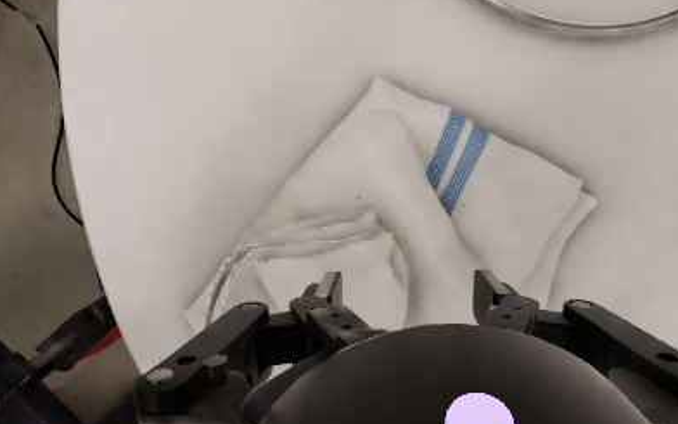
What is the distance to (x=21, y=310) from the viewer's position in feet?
3.729

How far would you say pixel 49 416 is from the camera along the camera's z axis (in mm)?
293

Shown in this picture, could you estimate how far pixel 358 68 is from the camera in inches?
10.06

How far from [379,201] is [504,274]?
3.37 inches

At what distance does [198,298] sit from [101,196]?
0.083 m

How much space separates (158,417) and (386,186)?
170 millimetres

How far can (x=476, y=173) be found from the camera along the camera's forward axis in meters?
0.243

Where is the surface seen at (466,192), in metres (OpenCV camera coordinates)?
(0.077, -0.011, 0.250)

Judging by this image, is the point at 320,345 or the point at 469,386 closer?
the point at 469,386

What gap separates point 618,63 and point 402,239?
0.526 feet

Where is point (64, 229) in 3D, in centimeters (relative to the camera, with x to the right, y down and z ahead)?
(-61.8, 4.3, 109.8)

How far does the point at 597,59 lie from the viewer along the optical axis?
241 millimetres

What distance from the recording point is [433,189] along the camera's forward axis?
9.93 inches

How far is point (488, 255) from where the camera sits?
25.0 cm

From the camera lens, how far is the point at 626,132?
0.804 ft

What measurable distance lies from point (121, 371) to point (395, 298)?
13.77 inches

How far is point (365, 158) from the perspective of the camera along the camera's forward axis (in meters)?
0.243

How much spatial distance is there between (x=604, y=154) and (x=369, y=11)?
0.161 metres

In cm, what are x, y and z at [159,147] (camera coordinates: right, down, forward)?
(-10.1, -3.7, 27.3)
